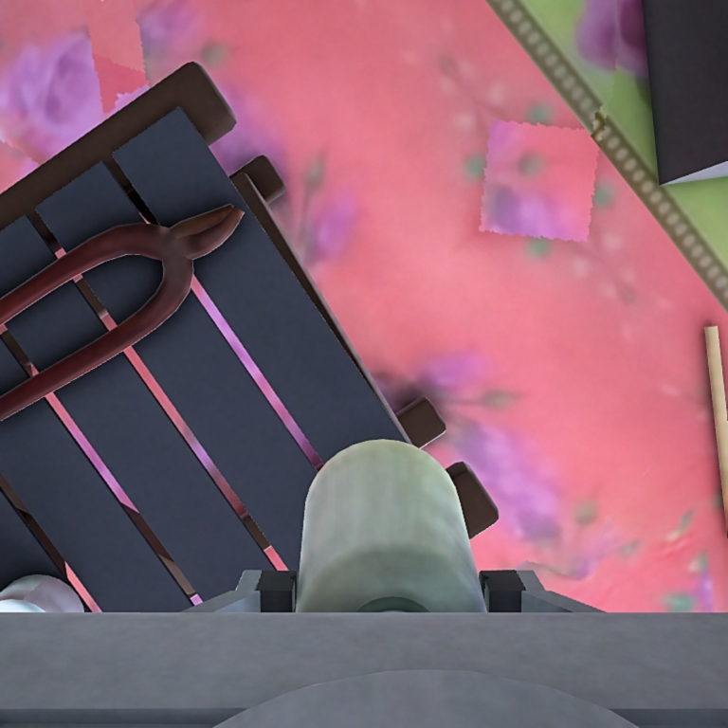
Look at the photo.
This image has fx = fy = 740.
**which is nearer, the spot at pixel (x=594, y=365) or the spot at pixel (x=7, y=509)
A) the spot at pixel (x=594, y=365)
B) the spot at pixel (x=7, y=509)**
B

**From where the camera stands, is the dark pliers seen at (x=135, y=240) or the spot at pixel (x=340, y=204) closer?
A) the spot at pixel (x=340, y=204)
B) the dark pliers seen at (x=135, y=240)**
B

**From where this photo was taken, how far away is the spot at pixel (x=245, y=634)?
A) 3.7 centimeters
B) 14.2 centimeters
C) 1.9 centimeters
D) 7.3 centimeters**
B

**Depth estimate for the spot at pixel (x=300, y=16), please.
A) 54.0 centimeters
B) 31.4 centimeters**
A

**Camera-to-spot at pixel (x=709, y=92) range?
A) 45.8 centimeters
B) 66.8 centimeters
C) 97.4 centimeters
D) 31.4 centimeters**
A

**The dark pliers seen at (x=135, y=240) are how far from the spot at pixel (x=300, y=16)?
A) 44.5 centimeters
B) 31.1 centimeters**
B

